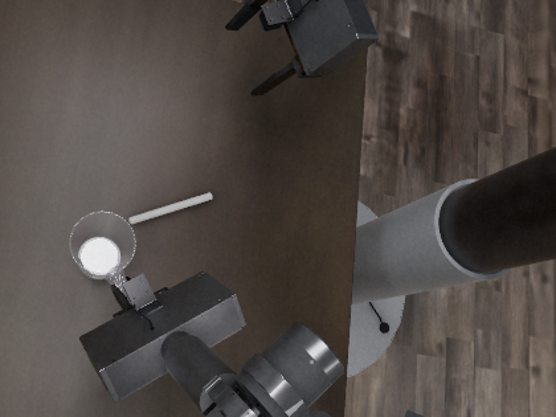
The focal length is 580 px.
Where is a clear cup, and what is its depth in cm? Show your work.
Location: (101, 231)
Edge pixels: (97, 279), (107, 212)
Apparent size = sqrt((107 - 97)^2 + (279 - 212)^2) = 68 px
True size ≈ 9.1 cm
Distance from the camera = focal length * true size / apparent size = 580 * 9.1 / 68 = 77.6 cm
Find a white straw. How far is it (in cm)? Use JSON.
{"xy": [185, 201], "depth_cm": 88.6}
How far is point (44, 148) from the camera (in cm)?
86.2
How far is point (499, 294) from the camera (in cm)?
191.7
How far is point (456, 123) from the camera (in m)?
2.006
